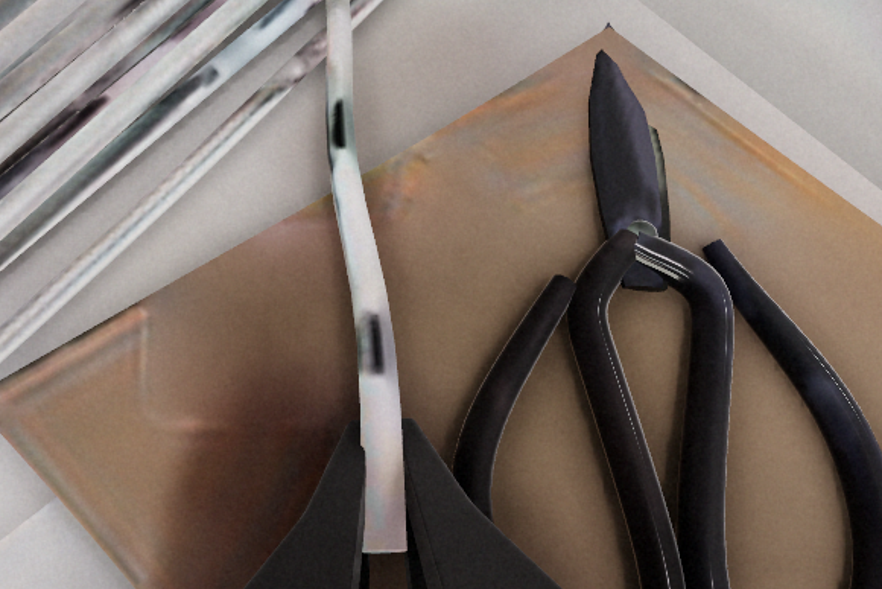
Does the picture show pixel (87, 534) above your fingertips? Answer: No.
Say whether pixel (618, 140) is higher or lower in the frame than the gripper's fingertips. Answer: Higher.
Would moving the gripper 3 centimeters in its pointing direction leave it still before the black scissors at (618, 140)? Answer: Yes.
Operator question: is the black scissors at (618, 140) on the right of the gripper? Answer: Yes.
